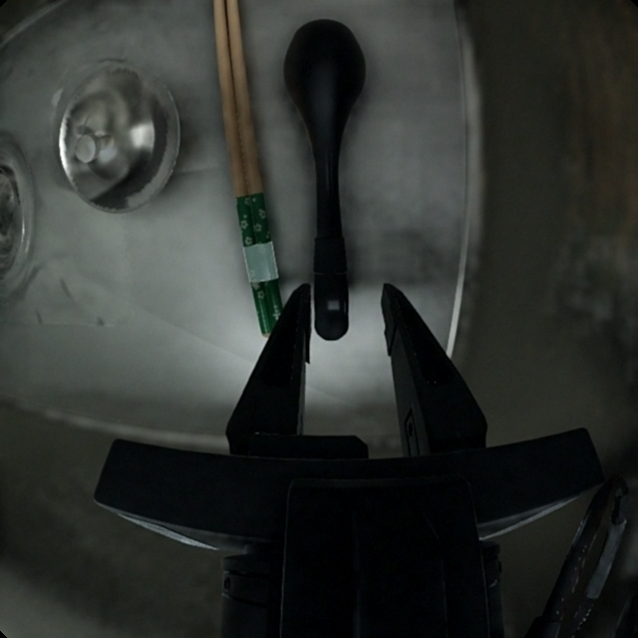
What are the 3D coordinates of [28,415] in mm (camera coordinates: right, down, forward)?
(-277, 92, 189)

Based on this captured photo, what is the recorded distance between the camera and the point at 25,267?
15.9 centimetres

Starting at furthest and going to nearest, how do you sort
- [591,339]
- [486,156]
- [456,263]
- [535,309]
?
[456,263] > [486,156] > [535,309] > [591,339]

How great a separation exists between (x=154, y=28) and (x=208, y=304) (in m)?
0.175

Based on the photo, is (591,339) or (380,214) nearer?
(591,339)

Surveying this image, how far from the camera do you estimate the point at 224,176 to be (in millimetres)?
138

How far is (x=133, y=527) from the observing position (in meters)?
0.122

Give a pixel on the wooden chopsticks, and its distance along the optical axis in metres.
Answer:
(260, 275), 0.148 metres

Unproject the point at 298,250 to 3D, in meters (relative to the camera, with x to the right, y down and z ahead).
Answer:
(-0.010, -0.034, 0.152)

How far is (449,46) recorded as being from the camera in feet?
0.352

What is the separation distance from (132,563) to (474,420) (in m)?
0.171

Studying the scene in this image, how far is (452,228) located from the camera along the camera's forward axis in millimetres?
146

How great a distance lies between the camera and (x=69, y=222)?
0.145m

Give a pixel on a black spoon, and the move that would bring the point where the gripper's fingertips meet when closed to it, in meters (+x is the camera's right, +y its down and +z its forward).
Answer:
(320, 65), offset (-0.010, -0.100, -0.023)

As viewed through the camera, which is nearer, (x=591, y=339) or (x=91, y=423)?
(x=591, y=339)

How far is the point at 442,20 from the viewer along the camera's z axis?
10.0 centimetres

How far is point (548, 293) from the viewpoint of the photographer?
0.300 feet

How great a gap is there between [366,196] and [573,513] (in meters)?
0.161

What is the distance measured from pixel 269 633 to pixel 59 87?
10.56 inches
